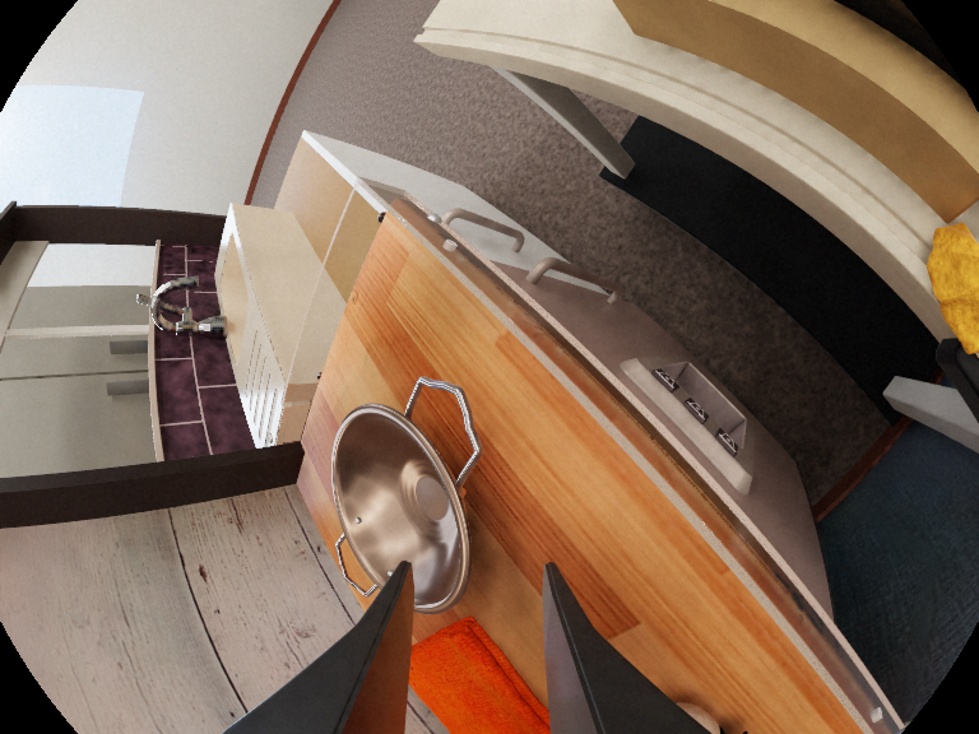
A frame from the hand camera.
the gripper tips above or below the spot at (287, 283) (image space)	Below
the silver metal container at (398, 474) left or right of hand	Left
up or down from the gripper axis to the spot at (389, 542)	Down
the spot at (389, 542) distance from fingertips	109mm
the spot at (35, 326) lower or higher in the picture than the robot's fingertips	Higher
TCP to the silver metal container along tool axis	96mm
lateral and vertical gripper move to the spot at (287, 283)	Left: 199mm and up: 114mm
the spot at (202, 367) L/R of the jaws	Left
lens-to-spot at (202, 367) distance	335mm
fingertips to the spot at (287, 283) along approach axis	258mm
